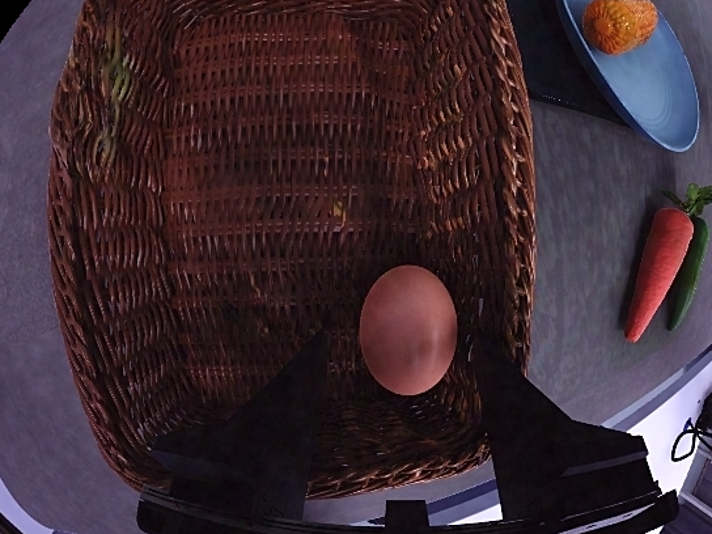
Operator: Tell me whether the carrot @ column 669, row 221 is left or right of the end effector.
Robot: right
Operator: What lateral offset do the fingertips have to make up to be aligned with the spot at column 292, row 21?
Robot: left 2.4 inches
Operator: Forward distance along the gripper's axis, fingertips to the carrot @ column 669, row 221?
Robot: around 3.9 inches
Operator: The spot at column 414, row 43, the spot at column 196, row 267: which is nearer to the fingertips?
Robot: the spot at column 196, row 267
Operator: 8.2 inches forward along the gripper axis — would that still leave it short of the spot at column 292, row 21? (yes/no)
Robot: no
